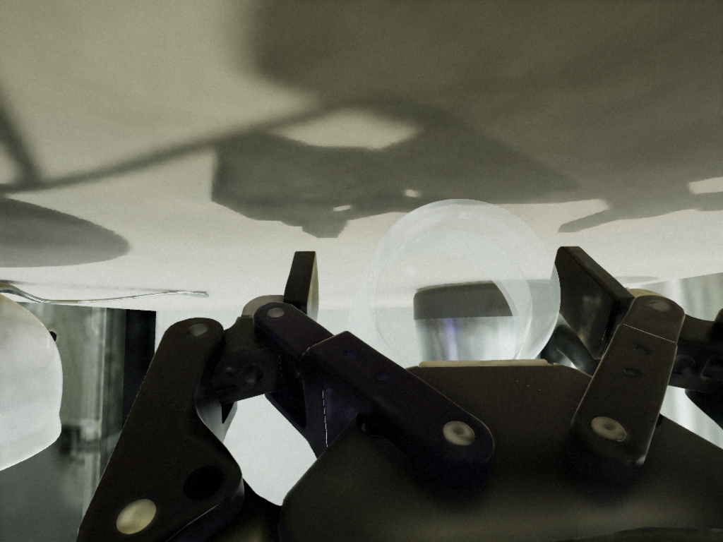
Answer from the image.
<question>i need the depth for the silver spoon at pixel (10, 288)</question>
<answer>0.272 m</answer>
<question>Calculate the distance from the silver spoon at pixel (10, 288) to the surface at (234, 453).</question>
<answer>1.323 m</answer>
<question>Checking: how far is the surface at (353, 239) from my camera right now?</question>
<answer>0.174 m</answer>
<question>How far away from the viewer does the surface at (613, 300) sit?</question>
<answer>0.122 m</answer>
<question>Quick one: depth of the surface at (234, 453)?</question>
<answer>1.437 m</answer>
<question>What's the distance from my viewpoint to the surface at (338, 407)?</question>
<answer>0.097 m</answer>
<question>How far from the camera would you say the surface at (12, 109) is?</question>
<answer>0.067 m</answer>
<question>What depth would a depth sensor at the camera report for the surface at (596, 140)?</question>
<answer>0.085 m</answer>
